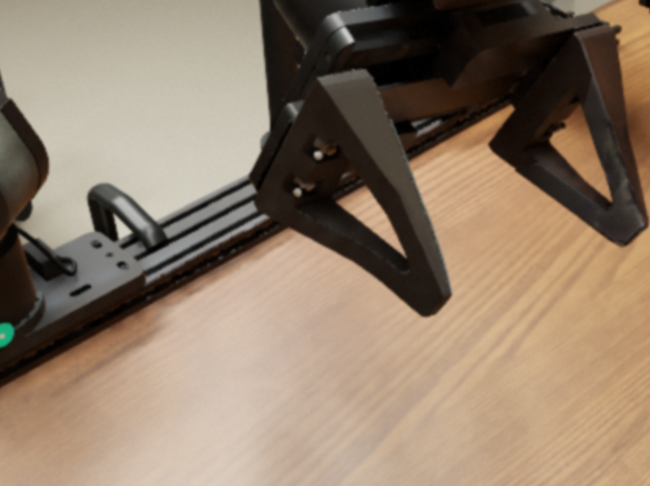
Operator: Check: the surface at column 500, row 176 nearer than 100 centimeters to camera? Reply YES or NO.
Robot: YES
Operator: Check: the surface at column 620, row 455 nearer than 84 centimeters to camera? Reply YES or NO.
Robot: YES
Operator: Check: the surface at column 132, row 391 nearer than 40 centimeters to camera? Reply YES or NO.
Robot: NO
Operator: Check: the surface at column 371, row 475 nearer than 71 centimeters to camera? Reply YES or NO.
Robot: YES
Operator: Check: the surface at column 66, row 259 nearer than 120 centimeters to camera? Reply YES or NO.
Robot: YES
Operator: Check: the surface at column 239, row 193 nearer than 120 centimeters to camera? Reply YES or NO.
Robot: YES
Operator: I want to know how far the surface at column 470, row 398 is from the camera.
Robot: 56.2 centimeters
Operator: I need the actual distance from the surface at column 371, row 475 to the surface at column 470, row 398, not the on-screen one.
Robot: 8.3 centimeters
